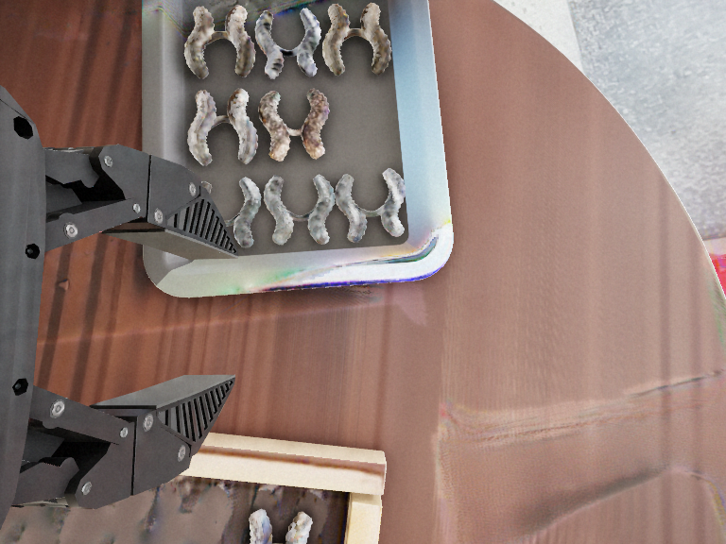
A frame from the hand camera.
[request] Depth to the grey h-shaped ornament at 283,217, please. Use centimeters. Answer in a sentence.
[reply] The grey h-shaped ornament at 283,217 sits about 26 cm away.
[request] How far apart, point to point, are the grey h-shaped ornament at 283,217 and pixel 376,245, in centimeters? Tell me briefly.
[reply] About 7 cm apart.
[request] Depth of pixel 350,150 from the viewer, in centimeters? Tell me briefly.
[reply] 27 cm from the camera.
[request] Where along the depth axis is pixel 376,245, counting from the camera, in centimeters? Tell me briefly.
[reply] Looks like 26 cm.
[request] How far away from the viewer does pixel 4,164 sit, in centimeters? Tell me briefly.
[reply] Estimated at 6 cm.
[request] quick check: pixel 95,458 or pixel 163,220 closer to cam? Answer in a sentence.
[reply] Pixel 95,458 sits closer.
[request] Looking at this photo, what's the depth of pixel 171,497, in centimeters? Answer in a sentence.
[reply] I'd say 24 cm.
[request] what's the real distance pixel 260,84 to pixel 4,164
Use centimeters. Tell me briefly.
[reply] Roughly 24 cm in a straight line.
